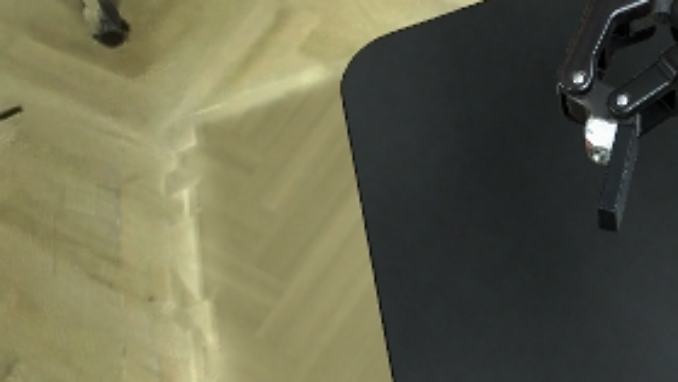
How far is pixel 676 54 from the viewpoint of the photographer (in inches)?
15.43

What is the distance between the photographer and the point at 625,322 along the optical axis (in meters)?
0.688

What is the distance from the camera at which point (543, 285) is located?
0.724 metres

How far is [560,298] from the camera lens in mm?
714

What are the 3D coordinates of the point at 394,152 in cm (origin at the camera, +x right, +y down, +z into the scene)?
(4.5, -3.0, 83.0)

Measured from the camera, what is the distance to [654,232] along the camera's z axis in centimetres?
71.6

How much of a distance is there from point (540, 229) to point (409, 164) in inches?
4.89

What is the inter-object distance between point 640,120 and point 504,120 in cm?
39.8

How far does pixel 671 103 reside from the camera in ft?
1.342

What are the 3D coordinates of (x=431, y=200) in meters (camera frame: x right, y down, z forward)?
(0.071, 0.007, 0.794)

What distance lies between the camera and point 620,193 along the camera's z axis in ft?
1.254

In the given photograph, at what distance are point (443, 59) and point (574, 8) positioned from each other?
0.112 metres

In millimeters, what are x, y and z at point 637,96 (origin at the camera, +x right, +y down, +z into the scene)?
(113, -36, 393)

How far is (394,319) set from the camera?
2.461ft

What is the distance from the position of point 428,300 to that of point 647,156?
18.8 cm

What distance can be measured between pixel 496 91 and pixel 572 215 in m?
0.133

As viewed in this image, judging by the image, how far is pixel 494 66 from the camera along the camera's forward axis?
33.12 inches

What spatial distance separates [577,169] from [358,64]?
0.725 ft
